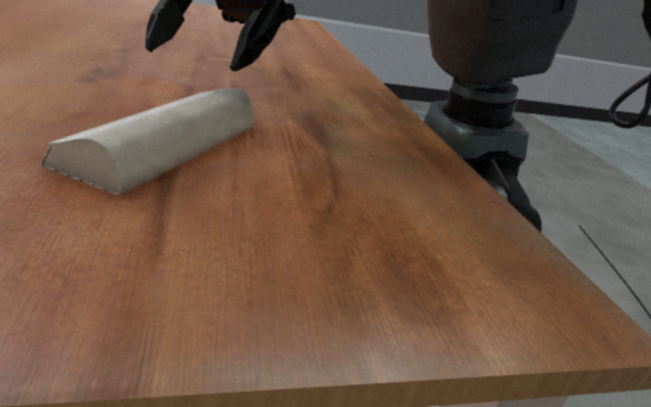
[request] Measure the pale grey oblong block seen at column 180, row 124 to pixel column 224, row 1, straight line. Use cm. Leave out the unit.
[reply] 16.1
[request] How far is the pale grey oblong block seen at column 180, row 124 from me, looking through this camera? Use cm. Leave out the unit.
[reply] 34.7
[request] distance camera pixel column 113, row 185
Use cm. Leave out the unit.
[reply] 30.2
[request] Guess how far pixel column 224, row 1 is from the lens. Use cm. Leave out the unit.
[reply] 44.0
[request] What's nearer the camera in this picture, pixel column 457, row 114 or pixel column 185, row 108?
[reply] pixel column 185, row 108
